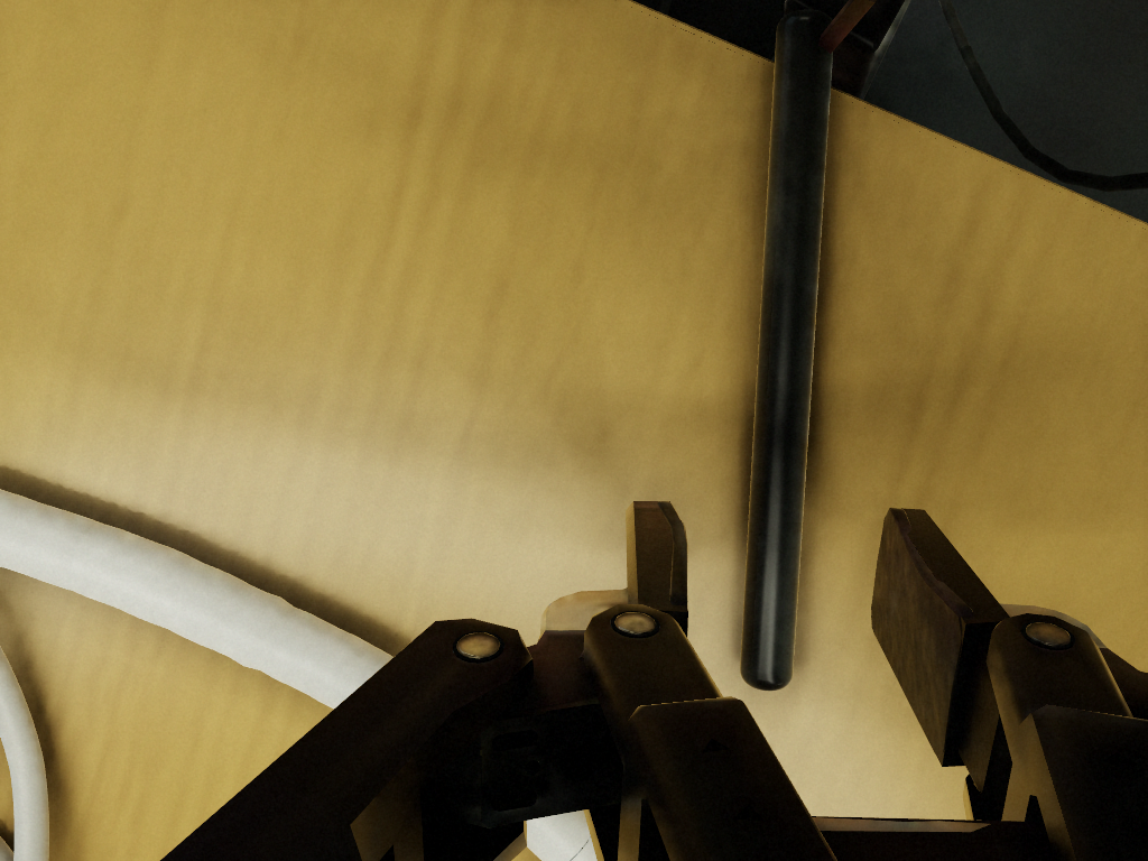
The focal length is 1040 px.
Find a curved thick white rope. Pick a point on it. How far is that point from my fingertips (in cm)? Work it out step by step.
Where the fingertips would meet: at (773, 558), depth ≈ 17.0 cm
Curved thick white rope: at (318, 666), depth ≈ 19.2 cm
Forward = object depth − fingertip depth = 19.2 − 17.0 = 2.2 cm
Right of the fingertips ≈ -8.0 cm
Down from the fingertips ≈ 2.3 cm
Distance = √(forward² + right² + down²) = √(2.2² + (-8.0)² + 2.3²) = 8.6 cm
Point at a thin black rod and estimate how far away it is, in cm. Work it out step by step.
Location: (778, 424)
Opposite edges: (766, 690), (806, 10)
Span in pixels = √((806 − 766)² + (690 − 10)²) = 681 px
Physical span ≈ 12.1 cm
Depth = focal length × physical span ÷ span in pixels = 1040 × 12.1 ÷ 681 = 18.5 cm
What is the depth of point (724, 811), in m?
0.086
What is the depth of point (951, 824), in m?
0.097
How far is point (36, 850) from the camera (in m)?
0.201
